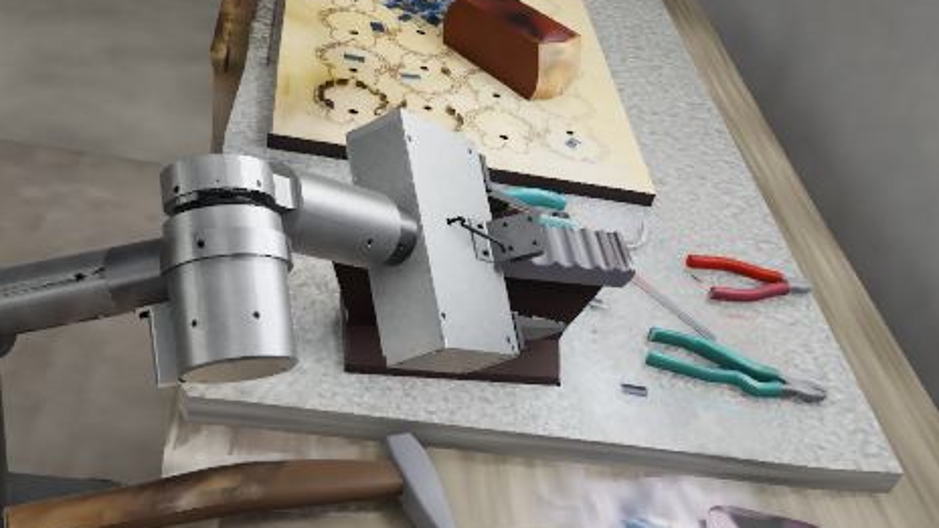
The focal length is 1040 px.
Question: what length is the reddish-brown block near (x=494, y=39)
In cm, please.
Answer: 17 centimetres

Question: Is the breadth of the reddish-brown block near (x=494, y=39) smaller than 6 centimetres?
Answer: no

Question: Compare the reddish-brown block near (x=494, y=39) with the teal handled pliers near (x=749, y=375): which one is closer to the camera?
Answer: the teal handled pliers

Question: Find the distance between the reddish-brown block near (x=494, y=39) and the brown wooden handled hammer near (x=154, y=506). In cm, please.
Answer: 74 centimetres

